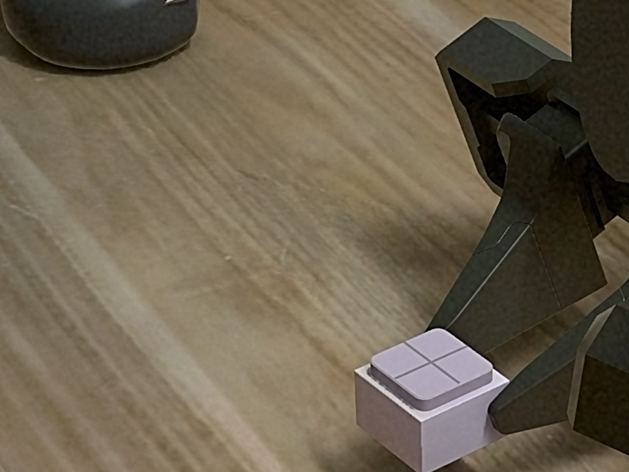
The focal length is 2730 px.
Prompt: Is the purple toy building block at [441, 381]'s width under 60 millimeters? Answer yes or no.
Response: yes

